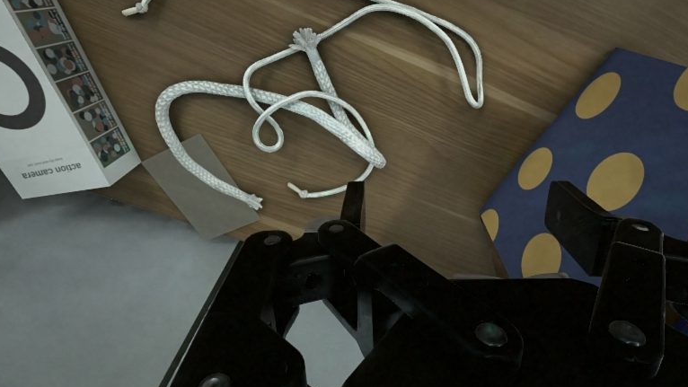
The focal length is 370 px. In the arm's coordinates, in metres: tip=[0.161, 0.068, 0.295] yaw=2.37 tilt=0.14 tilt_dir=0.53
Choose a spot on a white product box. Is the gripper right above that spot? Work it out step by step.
White product box: pixel (37, 119)
Where the gripper would land: (416, 63)
Gap right in the image ~ -0.385 m
Gap up in the image ~ -0.043 m
Image right, in the arm's axes = (cos(yaw), sin(yaw)) = (cos(2.37), sin(2.37)) = (-0.717, 0.697)
Image up, in the arm's axes = (-sin(yaw), cos(yaw)) = (-0.697, -0.717)
Move = gap right * image right + gap up * image up = -0.385 * (-0.717, 0.697) + (-0.043) * (-0.697, -0.717) = (0.306, -0.238) m
New position = tip + move = (0.161, 0.068) + (0.306, -0.238) = (0.467, -0.170) m
Length of the move = sqrt(0.306**2 + (-0.238)**2) = 0.388 m
Lined up (within 0.02 m)? 0.388 >= 0.02, so no
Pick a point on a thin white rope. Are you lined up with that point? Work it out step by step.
Thin white rope: pixel (401, 9)
Where the gripper would land: (416, 63)
Gap right in the image ~ -0.018 m
Gap up in the image ~ 0.055 m
Image right, in the arm's axes = (cos(yaw), sin(yaw)) = (cos(2.37), sin(2.37)) = (-0.717, 0.697)
Image up, in the arm's axes = (-sin(yaw), cos(yaw)) = (-0.697, -0.717)
Move = gap right * image right + gap up * image up = -0.018 * (-0.717, 0.697) + 0.055 * (-0.697, -0.717) = (-0.025, -0.052) m
New position = tip + move = (0.161, 0.068) + (-0.025, -0.052) = (0.136, 0.016) m
Length of the move = sqrt((-0.025)**2 + (-0.052)**2) = 0.058 m
Lined up (within 0.02 m)? 0.058 >= 0.02, so no
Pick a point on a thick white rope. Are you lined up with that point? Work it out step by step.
Thick white rope: pixel (204, 87)
Where the gripper would land: (416, 63)
Gap right in the image ~ -0.230 m
Gap up in the image ~ -0.023 m
Image right, in the arm's axes = (cos(yaw), sin(yaw)) = (cos(2.37), sin(2.37)) = (-0.717, 0.697)
Image up, in the arm's axes = (-sin(yaw), cos(yaw)) = (-0.697, -0.717)
Move = gap right * image right + gap up * image up = -0.230 * (-0.717, 0.697) + (-0.023) * (-0.697, -0.717) = (0.181, -0.144) m
New position = tip + move = (0.161, 0.068) + (0.181, -0.144) = (0.342, -0.076) m
Length of the move = sqrt(0.181**2 + (-0.144)**2) = 0.231 m
Lined up (within 0.02 m)? 0.231 >= 0.02, so no
